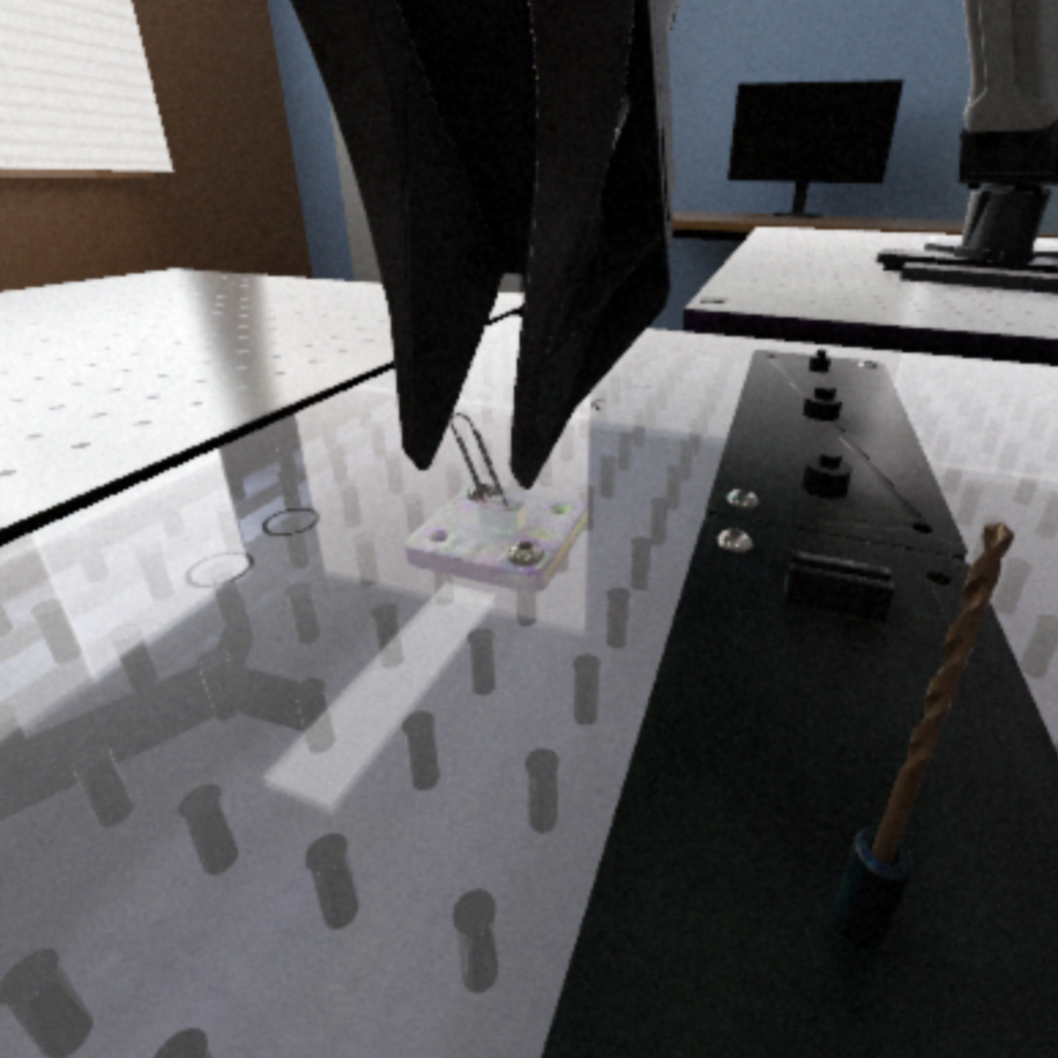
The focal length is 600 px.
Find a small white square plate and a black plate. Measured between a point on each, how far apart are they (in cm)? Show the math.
Small white square plate: pixel (539, 531), depth ≈ 16.4 cm
Black plate: pixel (783, 430), depth ≈ 23.4 cm
Gap in the image plane ≈ 9.5 cm
Depth gap = 23.4 - 16.4 = 7.0 cm
Total distance = √(gap in the image plane² + depth gap²) = √(9.5² + 7.0²) = 11.8 cm
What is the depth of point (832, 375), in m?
0.302
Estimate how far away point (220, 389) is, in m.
0.289
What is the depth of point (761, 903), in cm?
8.1
